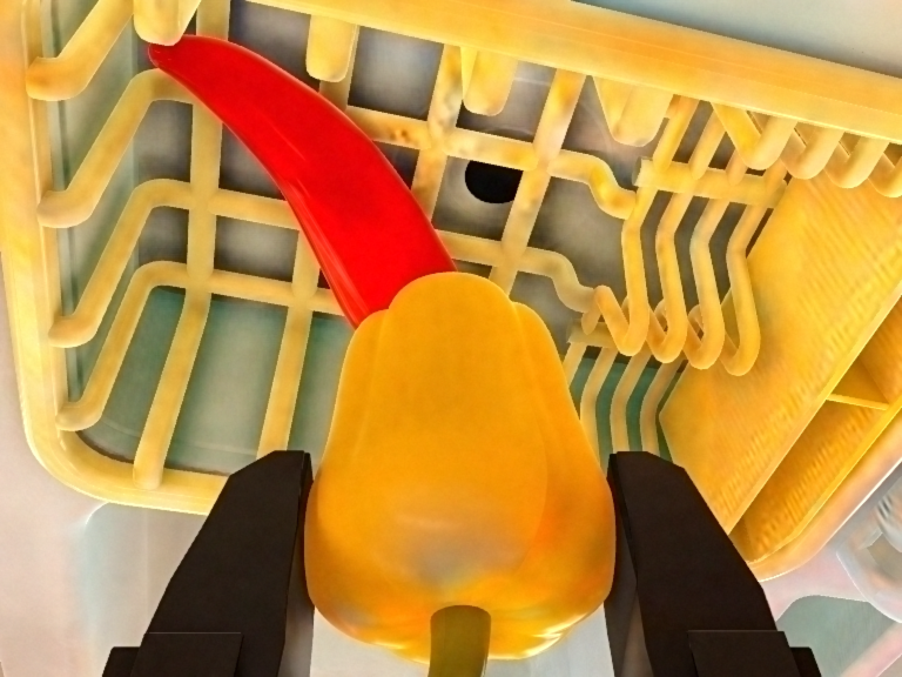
1. sideways offset the yellow dish rack at <822, 309> vs gripper
73 mm to the right.
2. sideways offset the red pepper at <300, 128> vs gripper
31 mm to the left.
3. Compute the distance along the gripper's forward axis from the finger tips to the red pepper at <300, 128>.
66 mm.
4. How far is the yellow dish rack at <822, 309> beyond where the jaws currently end, along the gripper axis?
49 mm.
